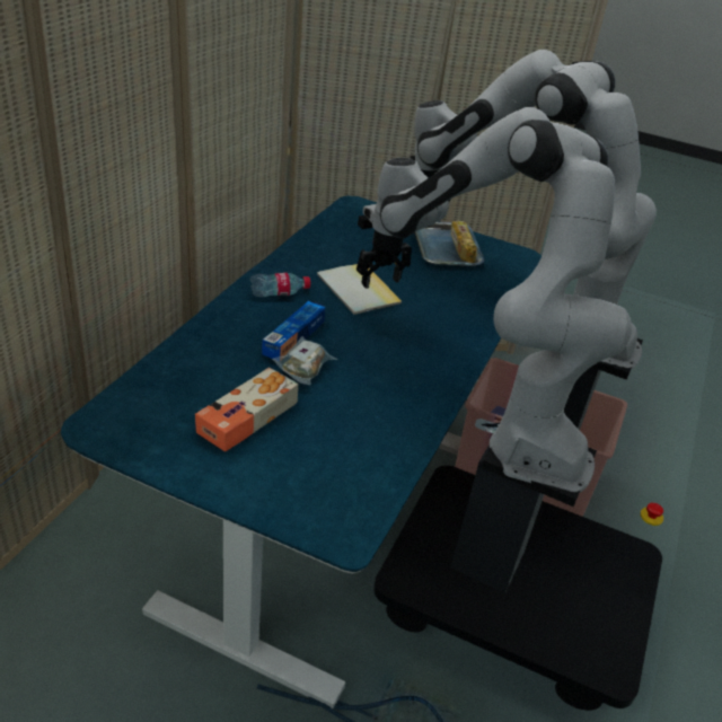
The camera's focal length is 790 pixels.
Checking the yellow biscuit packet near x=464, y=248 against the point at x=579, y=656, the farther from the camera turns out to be the yellow biscuit packet near x=464, y=248.
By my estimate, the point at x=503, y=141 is one hundred fifty-eight centimetres from the camera.
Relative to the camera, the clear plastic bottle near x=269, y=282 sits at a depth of two hundred six centimetres.
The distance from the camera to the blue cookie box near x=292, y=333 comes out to one hundred ninety centimetres.
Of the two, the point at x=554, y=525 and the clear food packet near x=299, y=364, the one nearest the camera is the clear food packet near x=299, y=364.
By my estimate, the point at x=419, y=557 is two hundred twenty-two centimetres from the camera.
